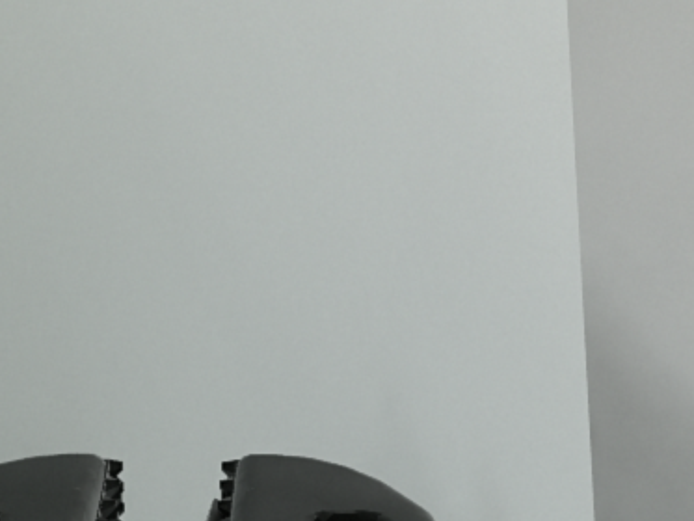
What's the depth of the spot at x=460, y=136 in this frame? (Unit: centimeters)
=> Maybe 38.5 cm.
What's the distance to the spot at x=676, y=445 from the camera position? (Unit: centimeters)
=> Close to 90.9 cm.
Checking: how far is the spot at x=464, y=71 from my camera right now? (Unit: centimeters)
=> Somewhere near 41.9 cm.
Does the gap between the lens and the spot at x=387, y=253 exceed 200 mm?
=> Yes
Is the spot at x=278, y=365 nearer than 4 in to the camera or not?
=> No
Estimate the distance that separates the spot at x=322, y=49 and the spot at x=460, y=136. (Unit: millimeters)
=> Around 83 mm.
